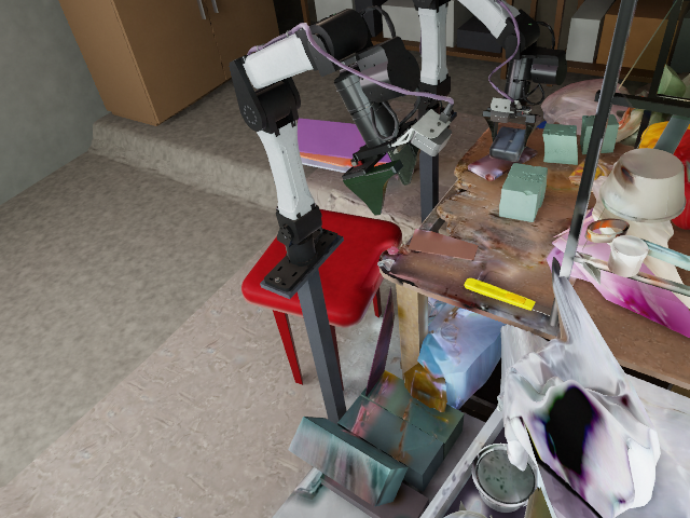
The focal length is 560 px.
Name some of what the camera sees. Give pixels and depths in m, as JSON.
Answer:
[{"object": "upturned white pot", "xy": [643, 195], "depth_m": 0.937}, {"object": "white plastic bag", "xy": [581, 396], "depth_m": 0.797}, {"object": "large streaky green block", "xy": [381, 477], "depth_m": 1.120}, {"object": "small blue-grey case", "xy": [512, 137], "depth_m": 1.399}]

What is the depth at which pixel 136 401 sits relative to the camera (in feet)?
6.20

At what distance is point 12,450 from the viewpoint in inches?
70.27

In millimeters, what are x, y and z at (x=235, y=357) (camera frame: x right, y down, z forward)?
(-389, 350, 1991)

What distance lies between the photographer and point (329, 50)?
752 mm

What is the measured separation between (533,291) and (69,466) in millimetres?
1480

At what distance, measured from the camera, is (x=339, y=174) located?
2.55m

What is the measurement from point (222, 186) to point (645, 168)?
2146 mm

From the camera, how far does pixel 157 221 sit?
2651 mm

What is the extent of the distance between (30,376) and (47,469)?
43.5 centimetres

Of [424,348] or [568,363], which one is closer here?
[568,363]

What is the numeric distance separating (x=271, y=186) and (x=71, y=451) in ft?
4.51

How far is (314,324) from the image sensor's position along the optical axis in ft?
4.48

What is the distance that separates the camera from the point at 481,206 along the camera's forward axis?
1.32 m

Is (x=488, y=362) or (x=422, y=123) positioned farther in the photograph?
(x=488, y=362)

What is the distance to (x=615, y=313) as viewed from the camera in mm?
1041

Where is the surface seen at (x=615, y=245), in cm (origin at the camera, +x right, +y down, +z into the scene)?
(41.3, -2.1, 85.8)

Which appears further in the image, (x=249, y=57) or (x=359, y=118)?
(x=249, y=57)
